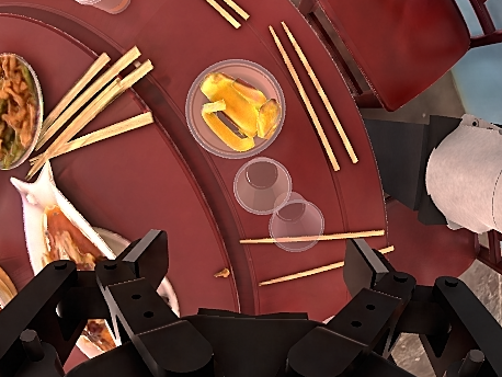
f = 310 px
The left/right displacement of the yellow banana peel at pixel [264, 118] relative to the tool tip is 0.005 m to the right.
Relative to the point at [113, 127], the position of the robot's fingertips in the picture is lower.
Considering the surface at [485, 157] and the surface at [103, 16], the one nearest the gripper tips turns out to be the surface at [485, 157].
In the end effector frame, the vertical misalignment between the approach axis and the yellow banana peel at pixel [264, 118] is 0.060 m up.
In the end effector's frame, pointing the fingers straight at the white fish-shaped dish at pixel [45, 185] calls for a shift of 0.312 m to the left and 0.024 m down.
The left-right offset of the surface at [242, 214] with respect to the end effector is 0.027 m to the left.
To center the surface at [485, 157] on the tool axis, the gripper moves 0.283 m to the right and 0.023 m up.
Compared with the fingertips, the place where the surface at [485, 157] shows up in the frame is higher.
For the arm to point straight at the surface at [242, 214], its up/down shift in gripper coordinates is 0.078 m down.
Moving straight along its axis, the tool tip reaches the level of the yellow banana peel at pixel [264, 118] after 0.227 m.
